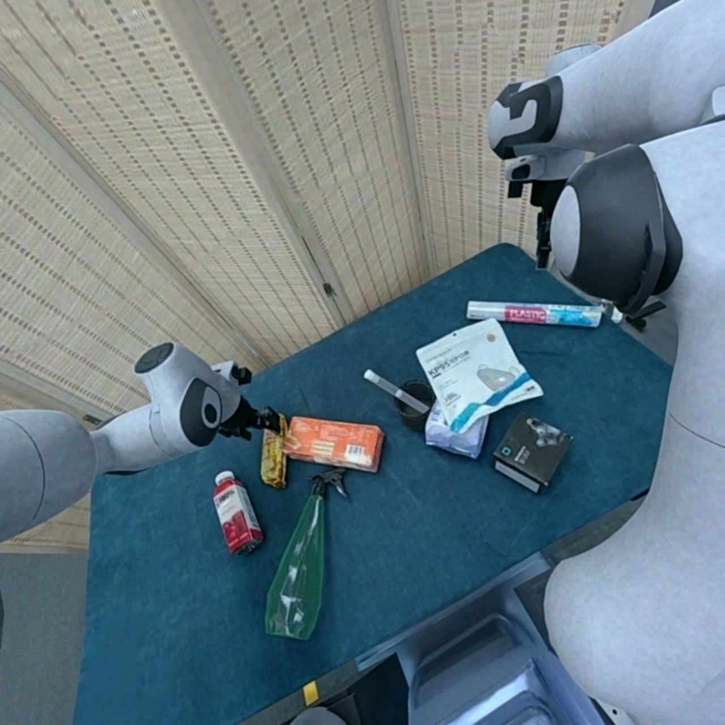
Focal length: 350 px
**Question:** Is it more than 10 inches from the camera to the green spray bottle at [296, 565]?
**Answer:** Yes

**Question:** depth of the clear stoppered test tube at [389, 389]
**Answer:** 28.9 inches

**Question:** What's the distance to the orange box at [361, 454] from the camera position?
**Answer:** 29.3 inches

